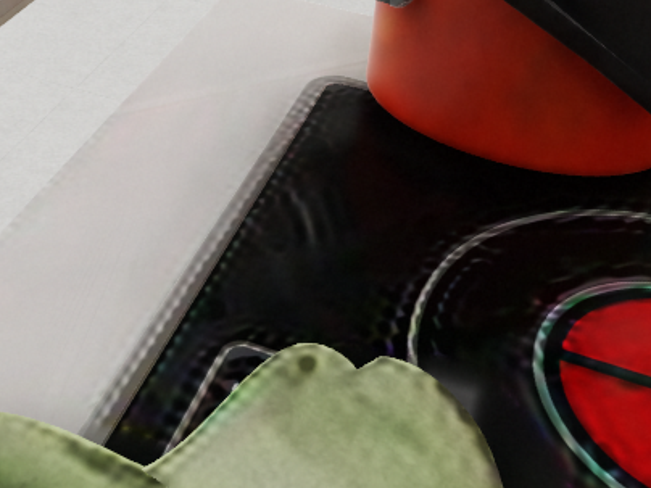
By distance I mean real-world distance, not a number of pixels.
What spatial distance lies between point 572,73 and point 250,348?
0.294ft

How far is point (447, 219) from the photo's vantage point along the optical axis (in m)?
0.208

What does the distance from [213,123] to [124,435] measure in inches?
4.19

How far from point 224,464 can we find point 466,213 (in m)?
0.096

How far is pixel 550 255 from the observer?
0.666 feet

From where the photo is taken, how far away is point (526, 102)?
20.3 centimetres

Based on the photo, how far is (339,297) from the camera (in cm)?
18.5

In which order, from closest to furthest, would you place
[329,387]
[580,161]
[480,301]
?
[329,387]
[480,301]
[580,161]

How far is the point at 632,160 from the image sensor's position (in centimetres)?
21.5

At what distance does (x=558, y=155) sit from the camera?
20.9 centimetres

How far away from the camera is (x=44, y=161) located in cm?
104.7

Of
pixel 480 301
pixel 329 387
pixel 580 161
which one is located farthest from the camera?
pixel 580 161

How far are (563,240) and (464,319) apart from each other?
0.037 m

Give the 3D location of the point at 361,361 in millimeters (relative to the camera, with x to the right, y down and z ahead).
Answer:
(7, 22, 173)

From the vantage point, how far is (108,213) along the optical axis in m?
0.206

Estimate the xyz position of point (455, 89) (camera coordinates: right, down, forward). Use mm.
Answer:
(29, -35, 208)

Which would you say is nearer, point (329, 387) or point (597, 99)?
point (329, 387)

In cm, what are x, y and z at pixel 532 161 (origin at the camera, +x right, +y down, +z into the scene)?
(4.6, -1.8, 21.0)

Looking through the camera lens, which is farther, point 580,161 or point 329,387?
point 580,161

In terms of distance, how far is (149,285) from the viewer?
190 mm

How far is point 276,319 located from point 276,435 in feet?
0.131

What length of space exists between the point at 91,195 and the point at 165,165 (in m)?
0.021
